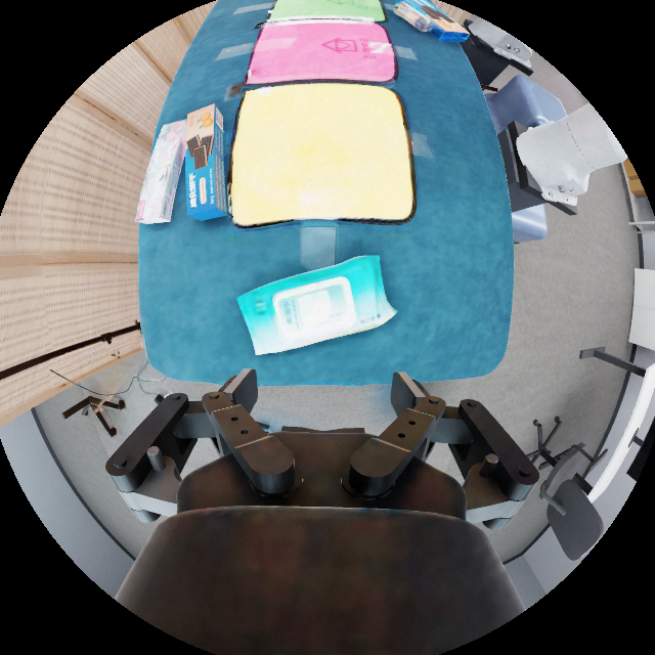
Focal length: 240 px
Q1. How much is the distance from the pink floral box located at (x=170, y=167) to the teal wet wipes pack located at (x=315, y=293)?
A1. roughly 332 mm

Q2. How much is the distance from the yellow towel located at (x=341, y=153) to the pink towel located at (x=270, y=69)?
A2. roughly 270 mm

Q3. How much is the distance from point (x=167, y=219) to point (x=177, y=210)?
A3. roughly 24 mm

